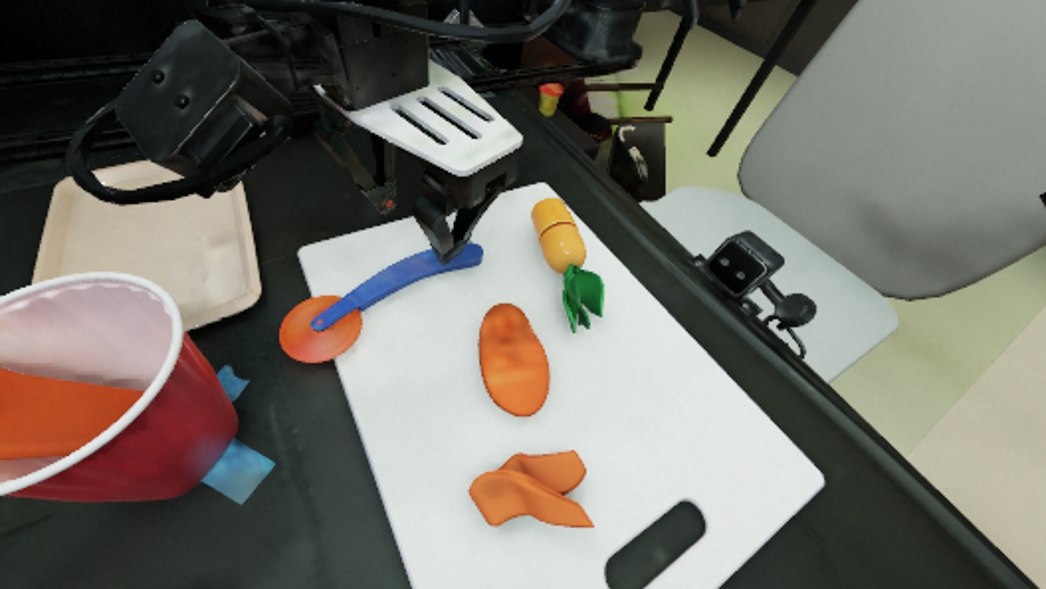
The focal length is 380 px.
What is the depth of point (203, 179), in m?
0.128
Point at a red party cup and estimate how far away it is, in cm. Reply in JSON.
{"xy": [24, 322], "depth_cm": 18.4}
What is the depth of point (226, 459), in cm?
24.1
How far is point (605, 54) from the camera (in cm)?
65.0
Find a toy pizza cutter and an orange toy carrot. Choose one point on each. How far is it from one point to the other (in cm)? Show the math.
Toy pizza cutter: pixel (329, 338), depth ~ 28.8 cm
Orange toy carrot: pixel (565, 240), depth ~ 33.4 cm
Gap across the image ~ 20.2 cm
Depth gap = 33.4 - 28.8 = 4.6 cm
Distance = sqrt(gap across the image**2 + depth gap**2) = sqrt(20.2**2 + 4.6**2) = 20.7 cm
